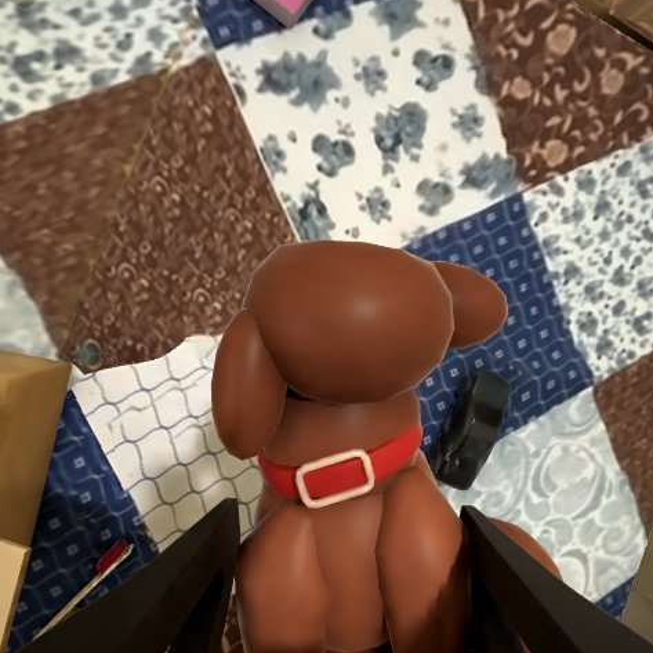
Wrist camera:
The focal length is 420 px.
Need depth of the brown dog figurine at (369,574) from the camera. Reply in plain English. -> The distance from the camera to the brown dog figurine at (369,574) is 9.1 cm.
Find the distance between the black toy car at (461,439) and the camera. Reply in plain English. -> The depth of the black toy car at (461,439) is 34.3 cm.
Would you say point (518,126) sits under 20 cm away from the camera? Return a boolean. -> False
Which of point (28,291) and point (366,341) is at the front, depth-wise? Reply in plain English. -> Of point (366,341) and point (28,291), the one nearer the lens is point (366,341).
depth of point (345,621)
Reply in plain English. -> Point (345,621) sits 9.2 cm from the camera.
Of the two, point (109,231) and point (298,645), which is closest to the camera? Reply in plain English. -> Between point (109,231) and point (298,645), the lens is nearest to point (298,645).
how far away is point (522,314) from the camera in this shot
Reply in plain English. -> From where the picture was taken, point (522,314) is about 38.6 cm away.
